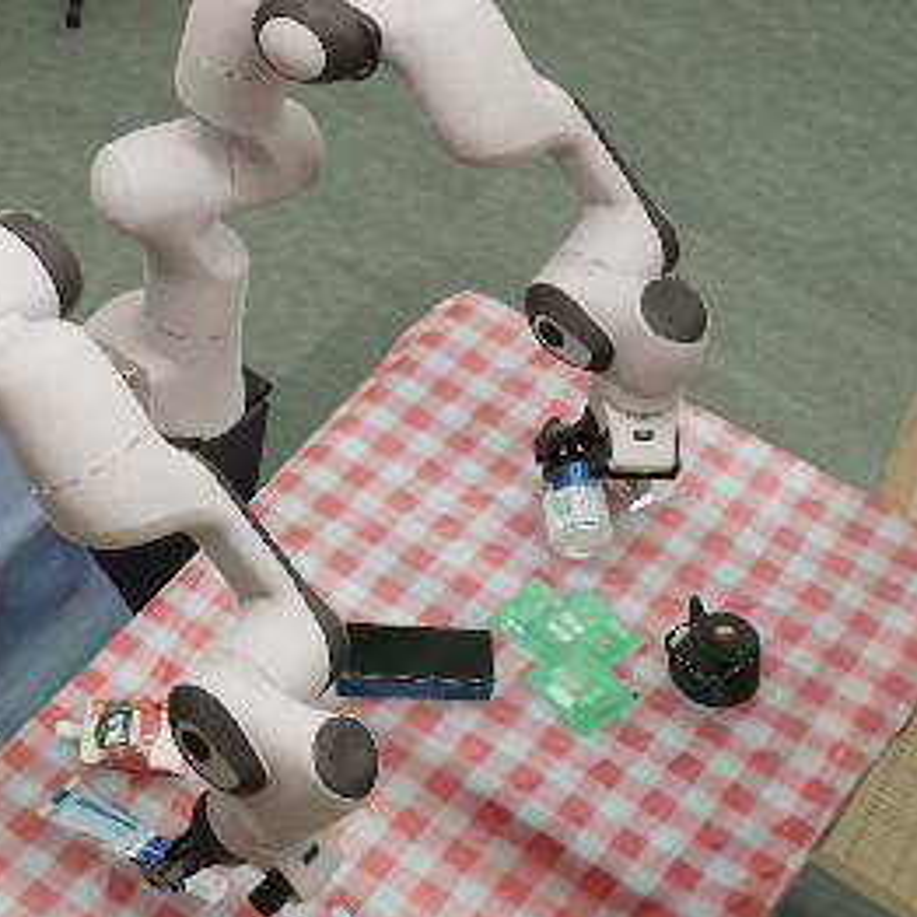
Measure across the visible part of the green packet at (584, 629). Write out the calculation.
True size: about 9.1 cm
Edge pixels: (556, 607), (622, 660)
Size in the image = sqrt((622 - 556)^2 + (660 - 607)^2) = 85 px
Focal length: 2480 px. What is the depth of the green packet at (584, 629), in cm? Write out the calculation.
Depth = focal length * true size / size in the image = 2480 * 9.1 / 85 = 265.5 cm
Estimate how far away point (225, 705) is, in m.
2.024
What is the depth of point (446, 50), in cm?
223.3
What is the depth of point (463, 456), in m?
2.803
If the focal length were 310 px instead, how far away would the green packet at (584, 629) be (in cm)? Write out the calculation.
Depth = focal length * true size / size in the image = 310 * 9.1 / 85 = 33.2 cm
